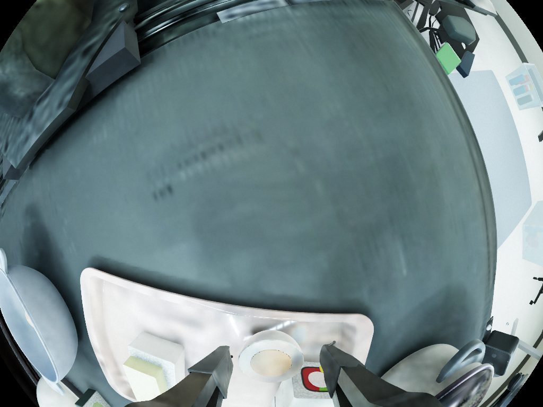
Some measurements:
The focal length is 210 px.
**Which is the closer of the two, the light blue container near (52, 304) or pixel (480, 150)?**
the light blue container near (52, 304)

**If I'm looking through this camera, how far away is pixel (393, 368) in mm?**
118 millimeters

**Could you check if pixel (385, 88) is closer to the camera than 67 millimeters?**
no

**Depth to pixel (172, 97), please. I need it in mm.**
120 millimeters

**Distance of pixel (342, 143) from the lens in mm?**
121 millimeters

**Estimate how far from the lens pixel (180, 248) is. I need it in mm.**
122 millimeters

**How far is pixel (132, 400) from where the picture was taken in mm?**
113 millimeters

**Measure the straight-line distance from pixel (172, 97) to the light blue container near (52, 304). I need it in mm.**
197 millimeters

